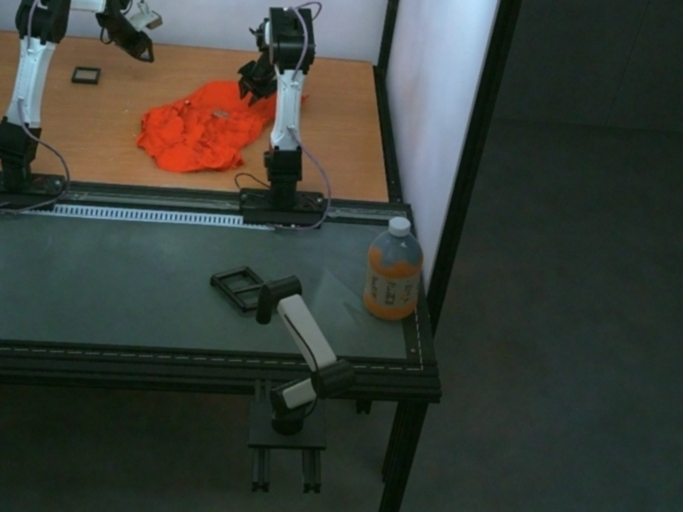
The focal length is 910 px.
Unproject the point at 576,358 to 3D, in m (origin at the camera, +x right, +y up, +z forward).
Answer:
(0.771, -0.337, 2.974)

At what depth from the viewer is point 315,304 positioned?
192.5 centimetres

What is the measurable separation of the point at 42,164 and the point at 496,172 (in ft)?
6.840

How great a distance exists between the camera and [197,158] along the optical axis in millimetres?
2226

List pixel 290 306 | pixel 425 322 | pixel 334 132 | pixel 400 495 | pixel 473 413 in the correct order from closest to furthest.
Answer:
pixel 290 306
pixel 425 322
pixel 400 495
pixel 334 132
pixel 473 413

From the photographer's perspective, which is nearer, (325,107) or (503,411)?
(325,107)

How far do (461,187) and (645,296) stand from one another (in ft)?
5.472

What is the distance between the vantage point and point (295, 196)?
213.8 centimetres

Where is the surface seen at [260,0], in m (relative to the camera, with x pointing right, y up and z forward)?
(-0.238, 0.749, 2.658)

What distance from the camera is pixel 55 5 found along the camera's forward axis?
6.422ft

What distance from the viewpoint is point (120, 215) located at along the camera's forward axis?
2.072 metres

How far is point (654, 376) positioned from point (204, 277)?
1.686 meters

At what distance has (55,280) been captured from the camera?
1891mm

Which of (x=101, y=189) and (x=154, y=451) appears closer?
(x=101, y=189)

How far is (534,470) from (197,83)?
1.464 meters

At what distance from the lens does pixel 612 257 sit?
3.408 metres

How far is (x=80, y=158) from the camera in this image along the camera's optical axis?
2.220 m
